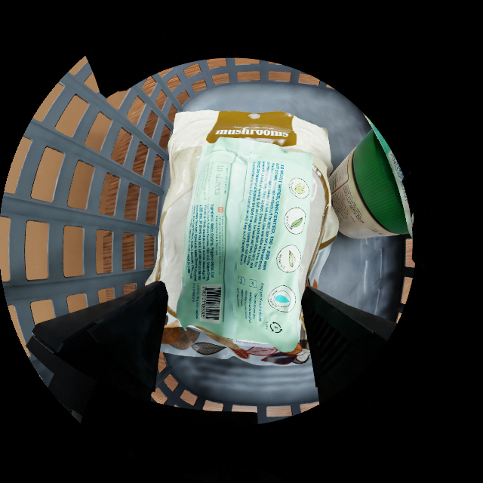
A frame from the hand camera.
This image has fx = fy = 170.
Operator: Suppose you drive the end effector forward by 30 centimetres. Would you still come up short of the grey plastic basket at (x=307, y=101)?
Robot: No
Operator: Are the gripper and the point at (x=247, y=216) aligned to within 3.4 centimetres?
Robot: No
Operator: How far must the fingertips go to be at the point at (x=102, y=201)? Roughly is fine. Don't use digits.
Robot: Twenty-four centimetres
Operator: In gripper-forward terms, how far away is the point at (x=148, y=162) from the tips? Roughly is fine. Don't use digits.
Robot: Five centimetres
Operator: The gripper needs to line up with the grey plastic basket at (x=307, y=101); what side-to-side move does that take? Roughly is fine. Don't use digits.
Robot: Nine centimetres to the right
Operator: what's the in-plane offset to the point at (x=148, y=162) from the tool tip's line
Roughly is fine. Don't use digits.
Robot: Seven centimetres to the left, eight centimetres up
